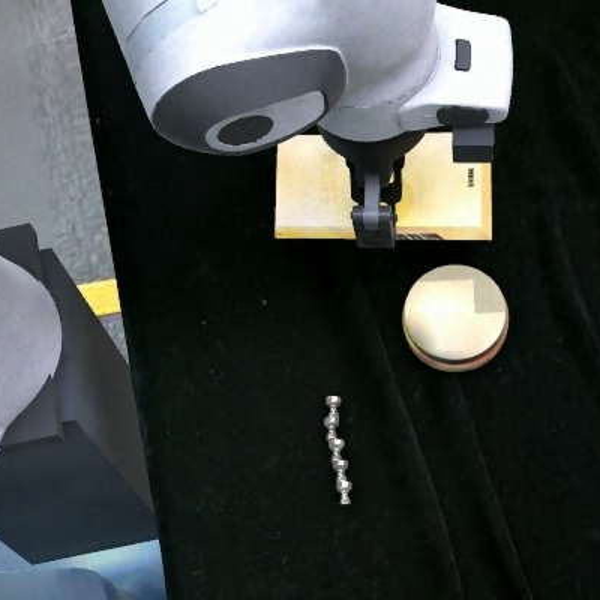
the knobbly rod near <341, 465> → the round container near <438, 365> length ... 10.0 centimeters
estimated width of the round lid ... 7.2 centimeters
